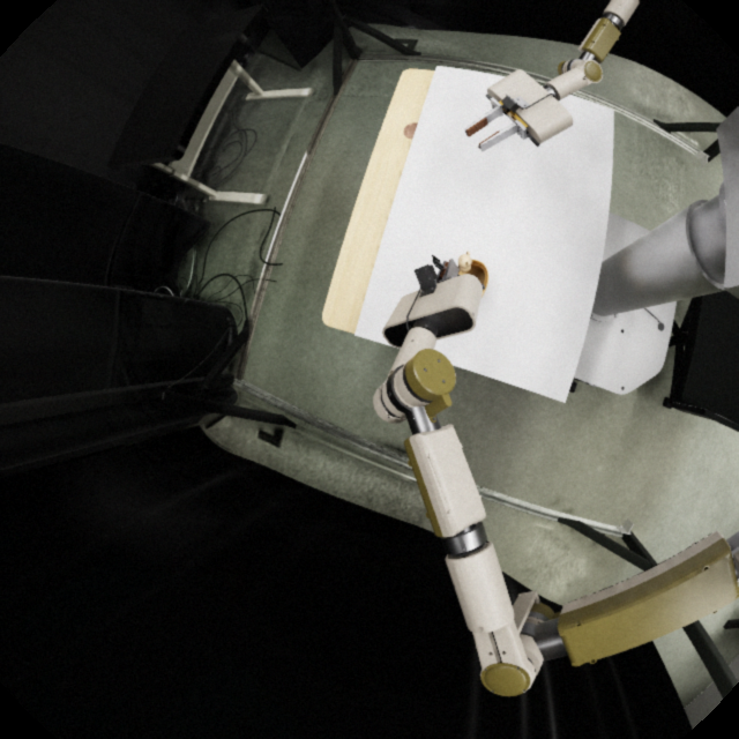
the point at <350, 539> depth (from camera): 1.236 m.
measured depth of the point at <498, 39>: 1.133 m.
distance camera to the point at <162, 300>: 1.188 m.
